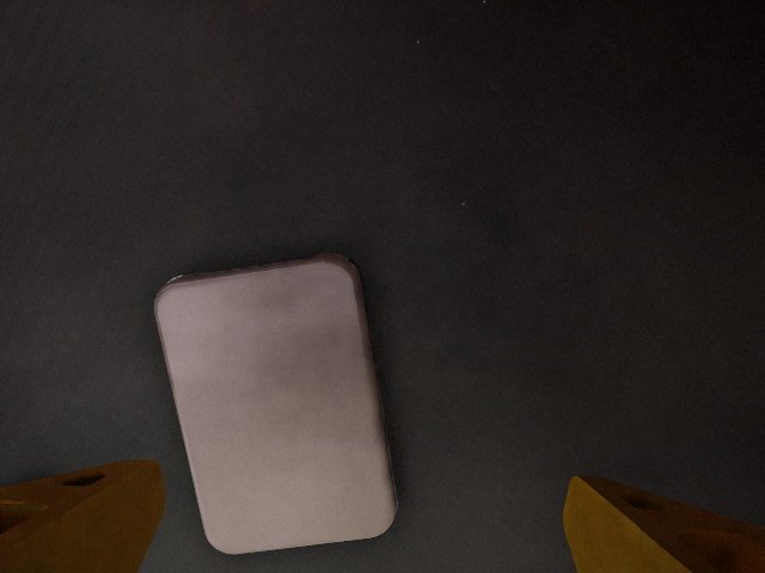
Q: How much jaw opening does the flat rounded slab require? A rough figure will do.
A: About 6 cm.
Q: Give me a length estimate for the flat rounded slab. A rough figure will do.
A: About 9 cm.
